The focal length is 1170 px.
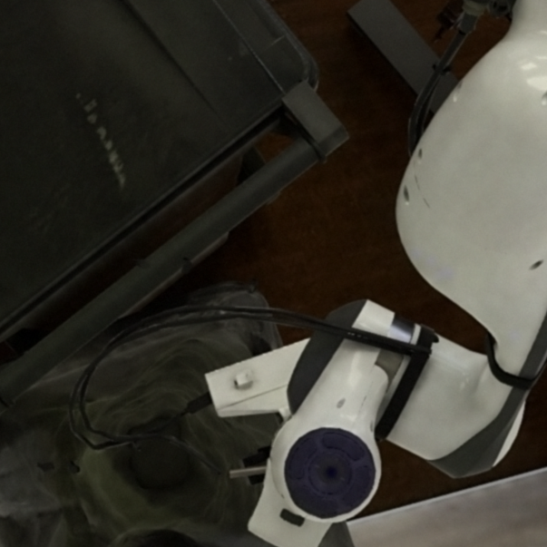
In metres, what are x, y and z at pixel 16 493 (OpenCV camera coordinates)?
(-0.271, 0.233, 1.246)

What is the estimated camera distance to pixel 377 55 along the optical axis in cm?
198.4

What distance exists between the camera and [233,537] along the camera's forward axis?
58.58 inches

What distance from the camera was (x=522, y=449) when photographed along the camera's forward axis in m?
1.94

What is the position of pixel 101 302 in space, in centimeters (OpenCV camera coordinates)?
(-15.2, 2.6, 103.9)

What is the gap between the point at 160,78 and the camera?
105.4cm

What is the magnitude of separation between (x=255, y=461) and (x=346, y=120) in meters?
0.97

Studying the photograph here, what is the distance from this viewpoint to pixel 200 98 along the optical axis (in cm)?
105.8

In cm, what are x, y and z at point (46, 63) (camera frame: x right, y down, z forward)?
(-20.0, -18.5, 104.5)

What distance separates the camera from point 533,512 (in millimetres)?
1590

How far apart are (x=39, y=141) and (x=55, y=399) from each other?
1.180ft

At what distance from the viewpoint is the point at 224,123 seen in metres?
1.06

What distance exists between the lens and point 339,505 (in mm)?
876

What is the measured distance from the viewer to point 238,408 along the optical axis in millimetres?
1047
